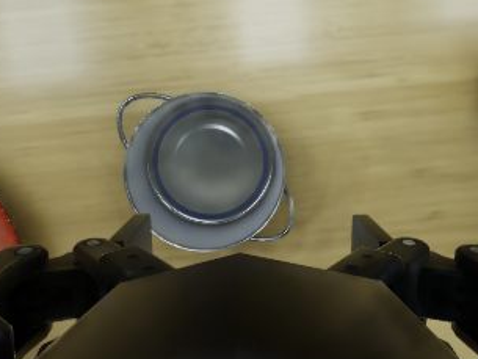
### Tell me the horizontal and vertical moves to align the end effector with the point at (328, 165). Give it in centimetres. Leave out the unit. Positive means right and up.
[6.6, 0.4]

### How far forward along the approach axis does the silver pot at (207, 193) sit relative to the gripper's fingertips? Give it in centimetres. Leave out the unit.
15.6

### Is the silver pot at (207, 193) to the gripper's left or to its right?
left

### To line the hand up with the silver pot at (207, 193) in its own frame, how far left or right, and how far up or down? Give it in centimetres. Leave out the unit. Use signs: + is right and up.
[-3.8, -1.9]

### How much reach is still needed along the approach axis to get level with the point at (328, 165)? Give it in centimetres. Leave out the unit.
16.1

